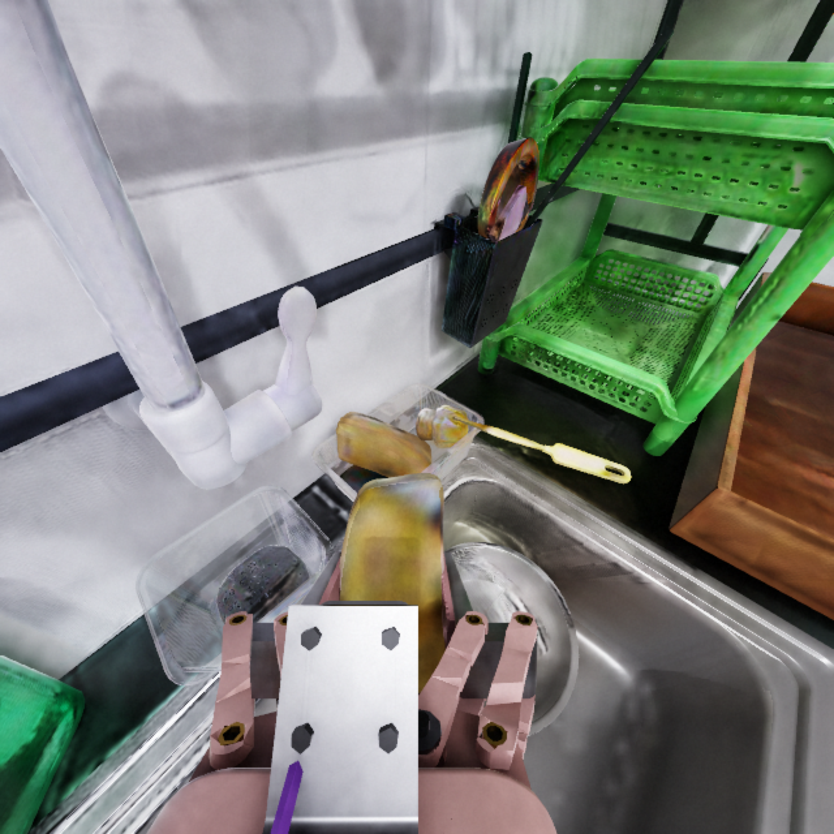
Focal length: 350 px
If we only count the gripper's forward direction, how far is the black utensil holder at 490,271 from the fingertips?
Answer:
15.2 cm
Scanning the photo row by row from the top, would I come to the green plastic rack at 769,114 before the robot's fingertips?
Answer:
yes
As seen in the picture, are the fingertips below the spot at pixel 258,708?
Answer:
no
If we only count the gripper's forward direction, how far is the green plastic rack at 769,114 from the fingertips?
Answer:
7.5 cm
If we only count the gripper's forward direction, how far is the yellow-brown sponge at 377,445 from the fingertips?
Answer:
15.9 cm
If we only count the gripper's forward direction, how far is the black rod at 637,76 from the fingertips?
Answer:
9.2 cm
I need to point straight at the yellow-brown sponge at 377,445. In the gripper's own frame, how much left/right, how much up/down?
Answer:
left by 2.7 cm, up by 4.5 cm
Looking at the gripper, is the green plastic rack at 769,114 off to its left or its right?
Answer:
right
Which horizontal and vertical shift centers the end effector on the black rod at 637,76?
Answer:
right by 18.0 cm, up by 33.6 cm
